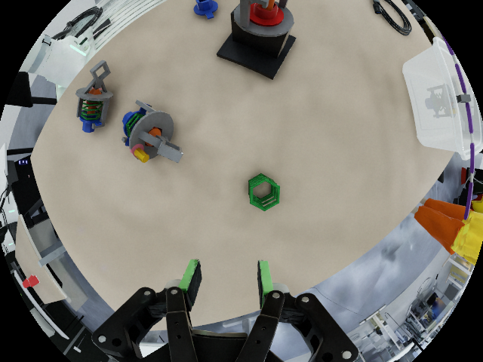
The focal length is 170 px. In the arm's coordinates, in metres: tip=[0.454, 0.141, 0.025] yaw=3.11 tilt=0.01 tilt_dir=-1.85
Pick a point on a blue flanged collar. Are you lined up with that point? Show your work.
Blue flanged collar: pixel (87, 127)
Spot straight below the gripper: (233, 226)
Error right in the image: about -0.228 m
Error up in the image: about 0.154 m
Image right, in the arm's axes = (cos(yaw), sin(yaw)) = (cos(3.11), sin(3.11)) = (-1.000, 0.032)
Image up, in the arm's axes = (-sin(yaw), cos(yaw)) = (-0.032, -1.000)
Move = error right * image right + error up * image up = -0.228 * (-1.000, 0.032) + 0.154 * (-0.032, -1.000) = (0.223, -0.161) m
Goal = tip + move = (0.454, 0.141) + (0.223, -0.161) = (0.677, -0.020) m
Distance to move = sqrt(0.223^2 + (-0.161)^2) = 0.275 m
Lined up (within 0.02 m)? 0.275 >= 0.02, so no
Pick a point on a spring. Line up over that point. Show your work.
Spring: pixel (277, 194)
Spot straight below the gripper: (233, 226)
Error right in the image: about 0.050 m
Error up in the image: about 0.056 m
Image right, in the arm's axes = (cos(yaw), sin(yaw)) = (cos(3.11), sin(3.11)) = (-1.000, 0.032)
Image up, in the arm's axes = (-sin(yaw), cos(yaw)) = (-0.032, -1.000)
Move = error right * image right + error up * image up = 0.050 * (-1.000, 0.032) + 0.056 * (-0.032, -1.000) = (-0.052, -0.054) m
Goal = tip + move = (0.454, 0.141) + (-0.052, -0.054) = (0.402, 0.087) m
Distance to move = sqrt((-0.052)^2 + (-0.054)^2) = 0.075 m
Lined up before moving (within 0.02 m)? 0.075 >= 0.02, so no
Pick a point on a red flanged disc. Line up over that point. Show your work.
Red flanged disc: pixel (273, 18)
Spot straight below the gripper: (233, 226)
Error right in the image: about 0.045 m
Error up in the image: about 0.245 m
Image right, in the arm's axes = (cos(yaw), sin(yaw)) = (cos(3.11), sin(3.11)) = (-1.000, 0.032)
Image up, in the arm's axes = (-sin(yaw), cos(yaw)) = (-0.032, -1.000)
Move = error right * image right + error up * image up = 0.045 * (-1.000, 0.032) + 0.245 * (-0.032, -1.000) = (-0.053, -0.244) m
Goal = tip + move = (0.454, 0.141) + (-0.053, -0.244) = (0.401, -0.103) m
Distance to move = sqrt((-0.053)^2 + (-0.244)^2) = 0.250 m
Lined up before moving (within 0.02 m)? 0.250 >= 0.02, so no
